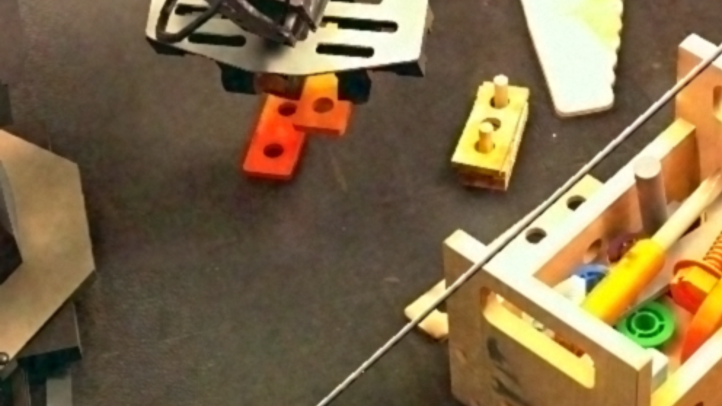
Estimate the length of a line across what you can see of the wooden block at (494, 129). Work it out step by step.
Real size ≈ 3.0 cm
Edge pixels: (468, 120), (513, 136)
Size in the image = √((513 − 468)² + (136 − 120)²) = 48 px
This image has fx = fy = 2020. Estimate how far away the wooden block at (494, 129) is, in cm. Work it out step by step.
Distance from the camera = focal length × real size / size in the image = 2020 × 3.0 / 48 = 126.2 cm
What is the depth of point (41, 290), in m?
1.135
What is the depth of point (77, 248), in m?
1.154
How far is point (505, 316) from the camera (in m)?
1.032
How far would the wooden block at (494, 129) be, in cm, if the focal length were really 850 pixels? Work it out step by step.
Distance from the camera = focal length × real size / size in the image = 850 × 3.0 / 48 = 53.1 cm
